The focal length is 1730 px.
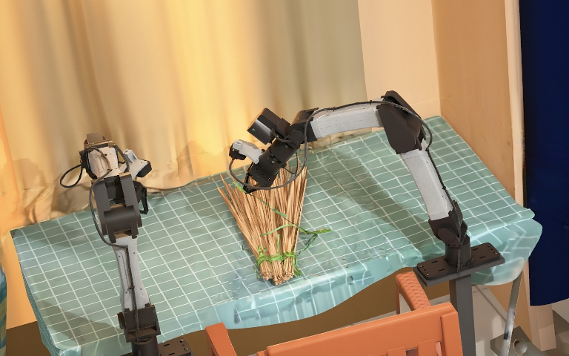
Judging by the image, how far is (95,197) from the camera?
381.5 centimetres

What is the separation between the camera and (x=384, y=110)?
13.134ft

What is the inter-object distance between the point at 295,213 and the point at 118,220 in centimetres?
75.8

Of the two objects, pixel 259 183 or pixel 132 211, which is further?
pixel 259 183

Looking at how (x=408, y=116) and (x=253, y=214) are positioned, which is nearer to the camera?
(x=408, y=116)

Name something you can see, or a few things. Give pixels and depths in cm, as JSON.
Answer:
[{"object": "green strip", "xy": [303, 230], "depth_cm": 441.0}]

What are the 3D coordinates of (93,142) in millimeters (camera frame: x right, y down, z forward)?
(-453, -85, 4110)

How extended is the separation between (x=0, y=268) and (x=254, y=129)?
83.8 centimetres

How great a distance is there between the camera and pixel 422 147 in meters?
4.069

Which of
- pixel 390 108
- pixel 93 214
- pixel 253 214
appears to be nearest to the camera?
pixel 93 214

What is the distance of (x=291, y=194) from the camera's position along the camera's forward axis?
455.0 centimetres

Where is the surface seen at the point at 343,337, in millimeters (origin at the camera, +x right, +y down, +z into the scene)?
(126, 340, 3688)

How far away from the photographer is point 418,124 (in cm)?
406.8

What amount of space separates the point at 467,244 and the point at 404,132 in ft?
1.141

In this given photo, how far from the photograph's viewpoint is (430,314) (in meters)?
3.719

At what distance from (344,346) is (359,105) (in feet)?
2.126

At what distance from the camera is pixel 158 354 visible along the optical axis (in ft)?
13.130

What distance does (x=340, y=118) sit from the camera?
160.41 inches
